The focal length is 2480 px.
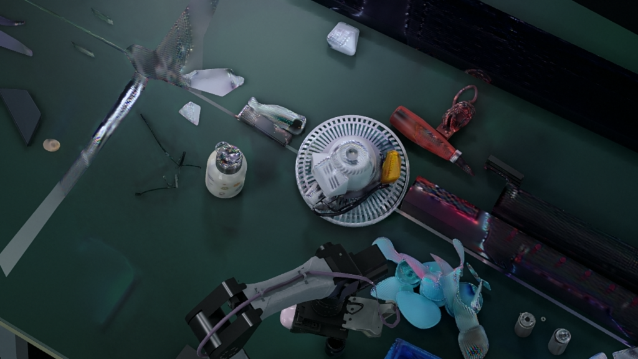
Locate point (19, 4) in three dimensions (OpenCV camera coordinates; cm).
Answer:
(-58.1, -34.0, 481.8)

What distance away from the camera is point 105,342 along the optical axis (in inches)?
179.13

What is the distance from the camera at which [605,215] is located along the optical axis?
4.744 metres

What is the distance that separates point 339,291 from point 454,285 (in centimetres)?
41.0

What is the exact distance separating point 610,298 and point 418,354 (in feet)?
1.242

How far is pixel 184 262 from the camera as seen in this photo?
4.628 meters

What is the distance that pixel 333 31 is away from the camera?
4816 mm

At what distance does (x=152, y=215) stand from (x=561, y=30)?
903 mm

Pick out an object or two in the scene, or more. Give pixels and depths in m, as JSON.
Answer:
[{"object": "long dark strip", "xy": [589, 288], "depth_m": 4.624}, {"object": "white desk fan", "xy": [339, 178], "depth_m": 4.576}]

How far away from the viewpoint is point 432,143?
186.46 inches

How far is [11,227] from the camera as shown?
15.179ft

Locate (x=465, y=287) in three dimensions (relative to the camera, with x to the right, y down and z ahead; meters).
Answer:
(0.274, 0.200, 4.628)

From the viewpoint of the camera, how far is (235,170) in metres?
4.585

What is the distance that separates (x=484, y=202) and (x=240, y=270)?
488 mm

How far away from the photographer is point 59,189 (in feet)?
15.307
